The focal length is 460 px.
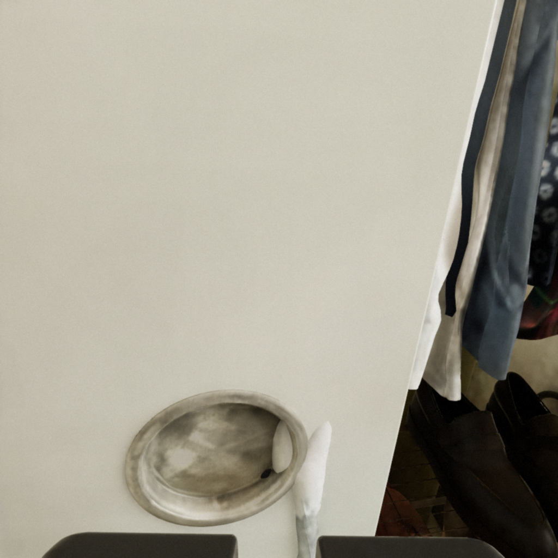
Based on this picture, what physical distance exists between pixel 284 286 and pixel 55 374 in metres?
0.07

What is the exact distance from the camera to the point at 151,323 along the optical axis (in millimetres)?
135

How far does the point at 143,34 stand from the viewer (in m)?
0.10

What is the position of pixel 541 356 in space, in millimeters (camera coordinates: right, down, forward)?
(498, 147, 873)

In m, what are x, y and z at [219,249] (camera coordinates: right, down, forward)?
(-0.017, -0.008, 0.130)

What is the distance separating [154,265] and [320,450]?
0.10 meters

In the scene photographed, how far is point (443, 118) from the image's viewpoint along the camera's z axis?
0.13 metres

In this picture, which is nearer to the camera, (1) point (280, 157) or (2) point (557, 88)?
(1) point (280, 157)

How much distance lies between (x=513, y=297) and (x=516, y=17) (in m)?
0.19

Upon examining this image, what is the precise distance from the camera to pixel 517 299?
13.04 inches

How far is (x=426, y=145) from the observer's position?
0.13 meters

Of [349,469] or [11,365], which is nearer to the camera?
[11,365]

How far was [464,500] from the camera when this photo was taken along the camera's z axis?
64.5 cm

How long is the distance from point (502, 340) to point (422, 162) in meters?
0.26

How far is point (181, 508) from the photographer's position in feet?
0.57

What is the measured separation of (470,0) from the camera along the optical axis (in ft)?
0.38

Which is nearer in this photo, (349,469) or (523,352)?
(349,469)

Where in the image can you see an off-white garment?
[443, 362]
